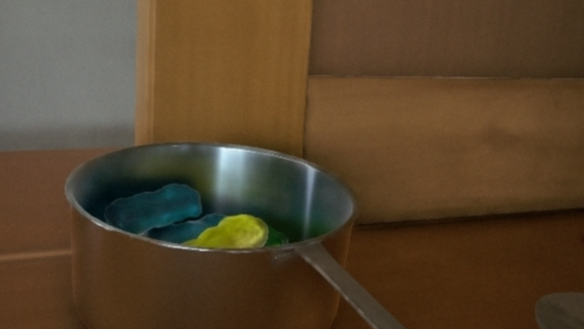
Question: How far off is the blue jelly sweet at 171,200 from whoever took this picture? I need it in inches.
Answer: 6.8 in

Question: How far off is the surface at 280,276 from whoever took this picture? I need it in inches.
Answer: 5.1 in

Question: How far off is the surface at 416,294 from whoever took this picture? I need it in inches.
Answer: 6.9 in

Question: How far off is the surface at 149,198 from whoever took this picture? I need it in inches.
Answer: 6.8 in

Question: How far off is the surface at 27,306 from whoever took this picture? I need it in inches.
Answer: 5.9 in

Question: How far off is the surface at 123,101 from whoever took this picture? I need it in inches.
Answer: 11.8 in

